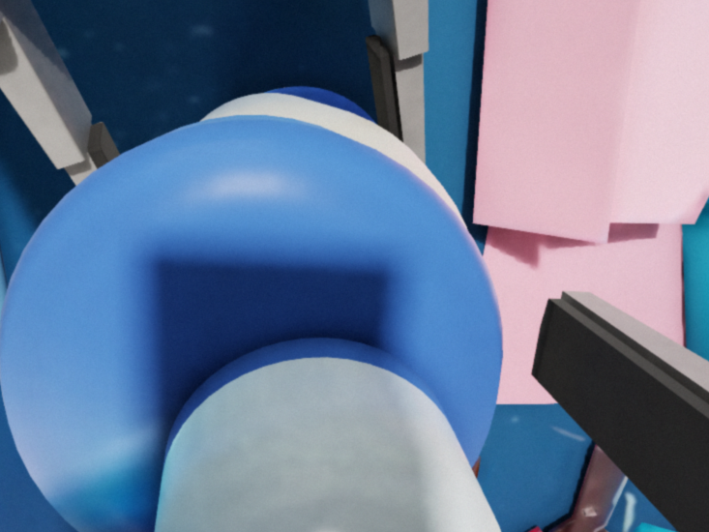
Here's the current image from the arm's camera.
Measured from the fingertips, the spot at [548, 216] is 0.187 meters away.
Measured from the fingertips, the spot at [584, 63] is 0.187 meters away.
Measured from the fingertips, the spot at [73, 169] is 0.074 meters away.
